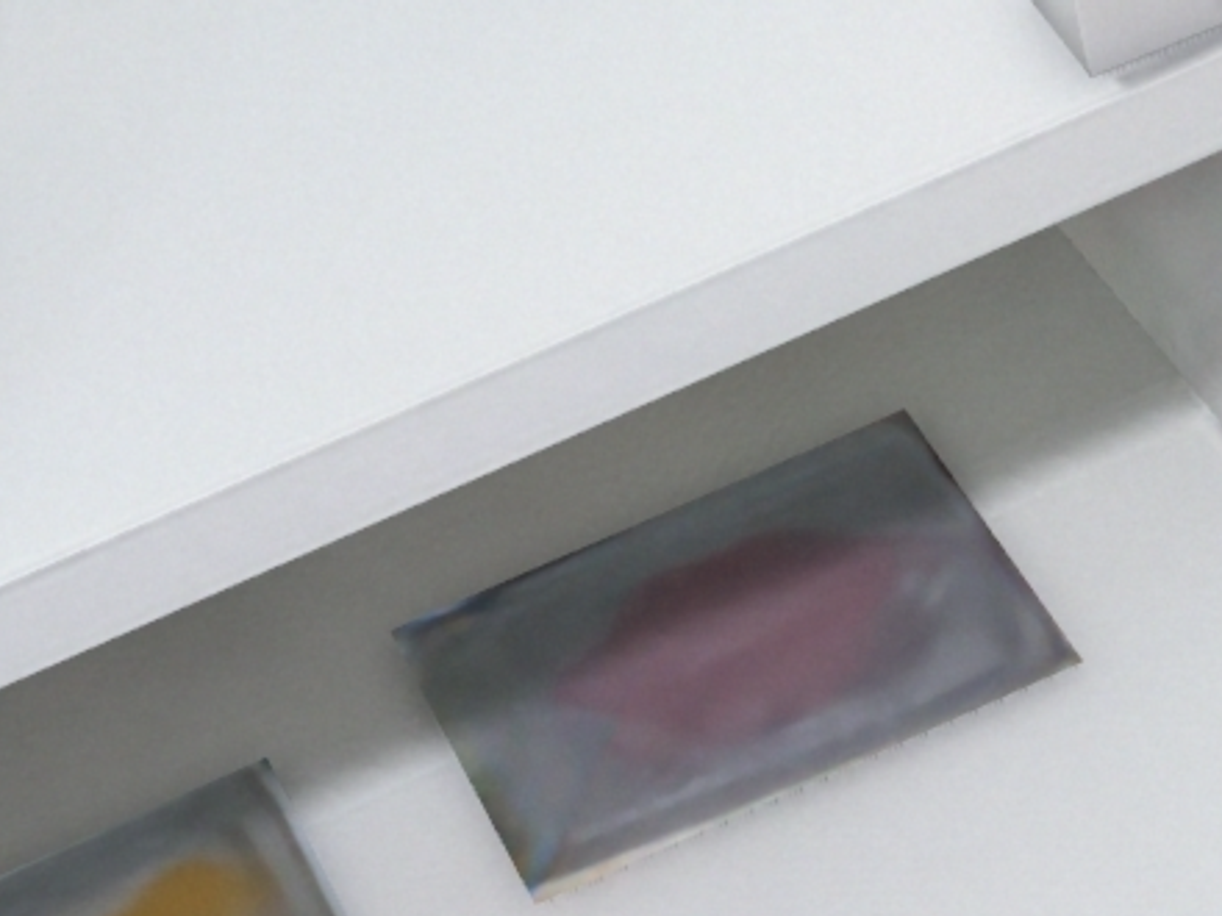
- the packet located at (792, 587), width
(in mm) Number only.
= 111
- Camera-to-packet located at (792, 587) range in mm? Number only.
= 863
